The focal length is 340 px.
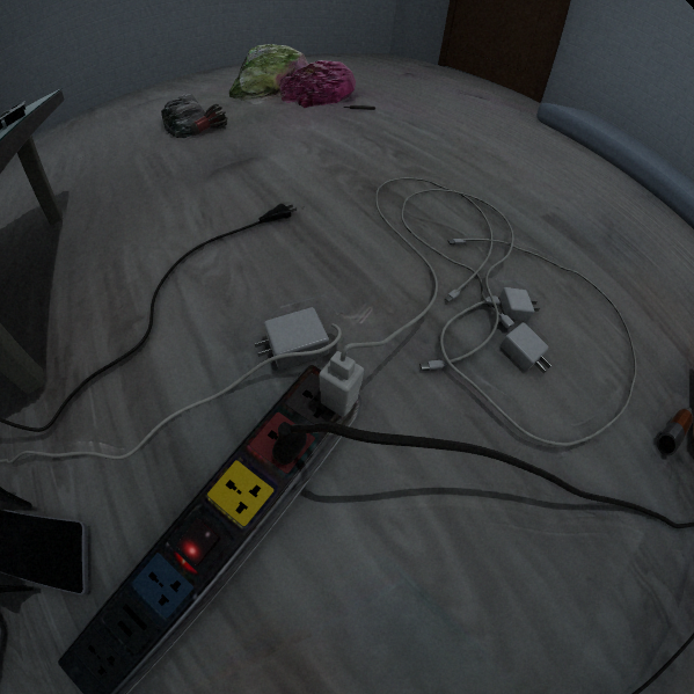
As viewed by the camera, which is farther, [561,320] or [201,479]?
[561,320]

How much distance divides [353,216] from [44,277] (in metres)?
0.56

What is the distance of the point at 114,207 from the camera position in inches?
21.38

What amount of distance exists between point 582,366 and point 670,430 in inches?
6.37

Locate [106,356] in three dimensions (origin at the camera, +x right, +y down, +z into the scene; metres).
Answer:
(-0.296, 0.010, 0.346)

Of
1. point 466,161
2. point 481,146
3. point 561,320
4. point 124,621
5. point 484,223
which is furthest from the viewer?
point 481,146

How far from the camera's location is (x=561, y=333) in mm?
408

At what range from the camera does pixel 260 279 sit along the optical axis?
42.7 cm

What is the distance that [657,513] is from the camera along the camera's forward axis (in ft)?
0.82

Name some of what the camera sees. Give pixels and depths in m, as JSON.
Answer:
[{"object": "dark grey power strip", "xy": [223, 548], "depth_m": 0.211}, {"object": "phone", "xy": [37, 546], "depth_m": 0.195}, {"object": "black unplugged cord", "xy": [274, 214], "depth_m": 0.494}]

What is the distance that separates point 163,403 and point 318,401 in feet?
0.56

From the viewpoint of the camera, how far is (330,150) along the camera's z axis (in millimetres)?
687

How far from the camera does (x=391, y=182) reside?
0.60 m

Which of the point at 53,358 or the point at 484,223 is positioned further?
the point at 484,223

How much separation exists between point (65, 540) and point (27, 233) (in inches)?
28.63

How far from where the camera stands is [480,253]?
49.1 cm

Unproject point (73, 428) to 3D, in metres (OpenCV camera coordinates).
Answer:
(-0.308, 0.090, 0.288)

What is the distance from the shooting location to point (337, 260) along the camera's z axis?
456mm
